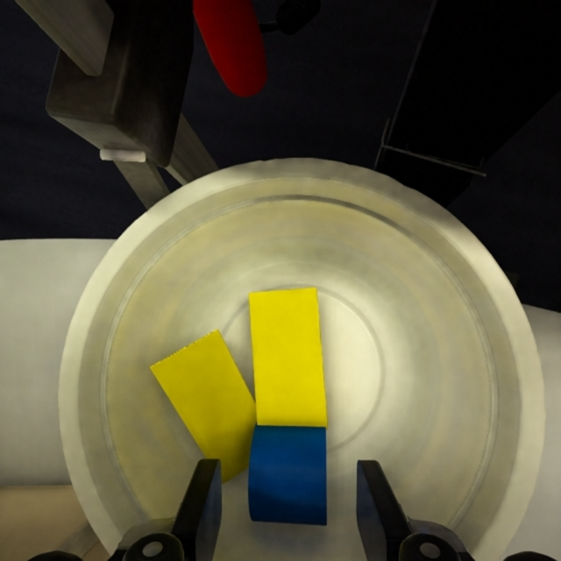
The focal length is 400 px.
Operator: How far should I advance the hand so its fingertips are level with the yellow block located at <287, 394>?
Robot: 3.8 cm
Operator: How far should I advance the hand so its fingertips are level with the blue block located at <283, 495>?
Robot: 1.9 cm
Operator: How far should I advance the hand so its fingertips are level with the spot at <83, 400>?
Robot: 0.6 cm
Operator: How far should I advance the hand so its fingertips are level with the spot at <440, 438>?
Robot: 2.2 cm
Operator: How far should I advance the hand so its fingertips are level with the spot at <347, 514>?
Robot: 2.7 cm
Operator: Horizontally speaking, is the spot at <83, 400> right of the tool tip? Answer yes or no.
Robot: no
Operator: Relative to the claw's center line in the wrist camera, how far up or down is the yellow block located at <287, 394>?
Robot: up 1.5 cm
